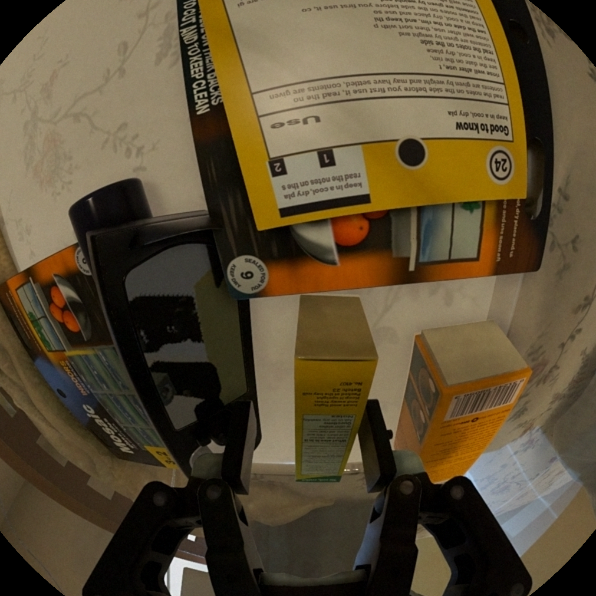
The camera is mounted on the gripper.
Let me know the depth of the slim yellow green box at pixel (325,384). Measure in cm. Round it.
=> 8
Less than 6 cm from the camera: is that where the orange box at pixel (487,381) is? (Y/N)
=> N
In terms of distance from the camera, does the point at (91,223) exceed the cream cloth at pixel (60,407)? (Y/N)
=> N
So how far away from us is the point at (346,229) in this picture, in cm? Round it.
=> 8
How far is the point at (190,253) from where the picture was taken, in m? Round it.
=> 0.08
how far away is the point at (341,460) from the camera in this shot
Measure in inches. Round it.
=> 4
